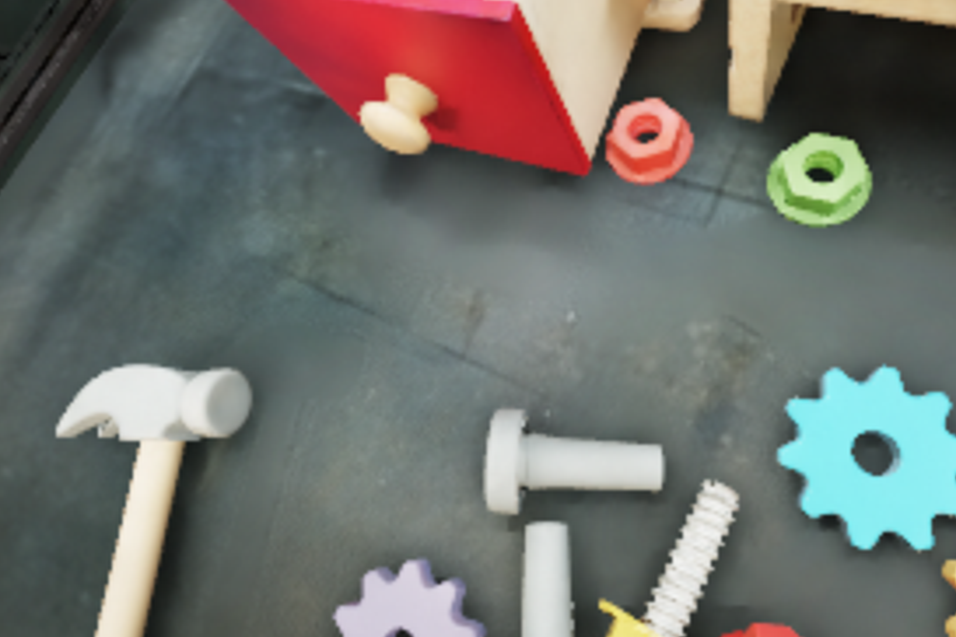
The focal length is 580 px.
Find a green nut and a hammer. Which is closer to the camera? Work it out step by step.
Green nut: pixel (849, 183), depth ≈ 19.5 cm
Hammer: pixel (127, 404), depth ≈ 22.6 cm
Comparison: 19.5 < 22.6
Closer to the camera: green nut
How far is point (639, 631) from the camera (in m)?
0.156
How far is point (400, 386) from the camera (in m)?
0.229
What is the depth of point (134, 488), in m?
0.221
